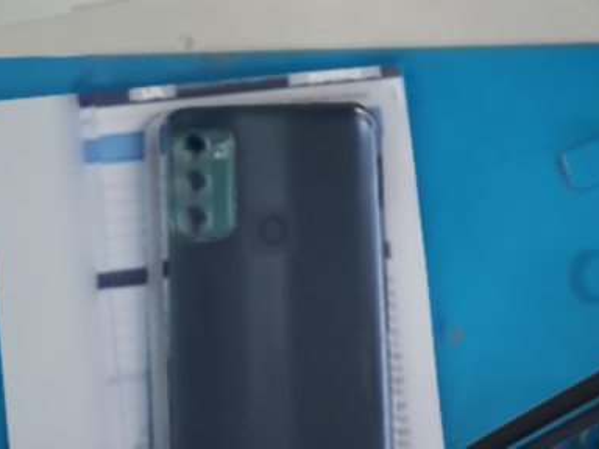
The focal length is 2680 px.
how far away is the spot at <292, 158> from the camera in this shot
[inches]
about 36.1 in
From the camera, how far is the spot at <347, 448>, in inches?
about 35.8 in
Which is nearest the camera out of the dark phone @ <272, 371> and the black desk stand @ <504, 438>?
the black desk stand
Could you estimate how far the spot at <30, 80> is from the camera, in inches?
about 36.6 in
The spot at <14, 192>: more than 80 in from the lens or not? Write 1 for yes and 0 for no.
0
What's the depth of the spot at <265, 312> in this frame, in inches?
about 35.9 in
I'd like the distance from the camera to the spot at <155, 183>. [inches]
about 36.3 in
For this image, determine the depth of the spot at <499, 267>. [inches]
about 36.4 in
